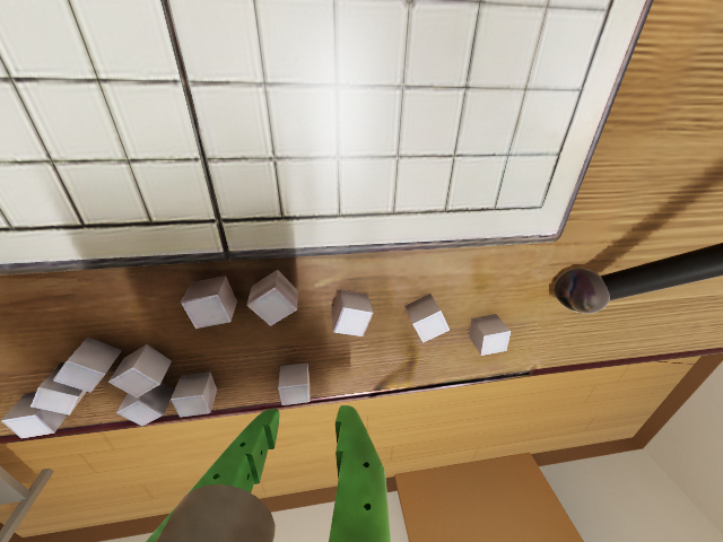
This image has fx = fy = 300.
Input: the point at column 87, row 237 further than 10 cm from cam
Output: Nope
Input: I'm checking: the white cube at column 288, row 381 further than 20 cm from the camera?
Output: Nope
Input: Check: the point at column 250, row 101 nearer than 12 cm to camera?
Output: Yep
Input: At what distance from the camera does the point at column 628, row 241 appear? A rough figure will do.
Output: Its depth is about 12 cm.
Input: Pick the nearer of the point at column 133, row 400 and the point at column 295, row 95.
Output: Pretty sure it's the point at column 295, row 95.
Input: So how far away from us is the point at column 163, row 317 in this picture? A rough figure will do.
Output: Maybe 10 cm.
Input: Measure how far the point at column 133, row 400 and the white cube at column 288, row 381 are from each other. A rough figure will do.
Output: approx 5 cm
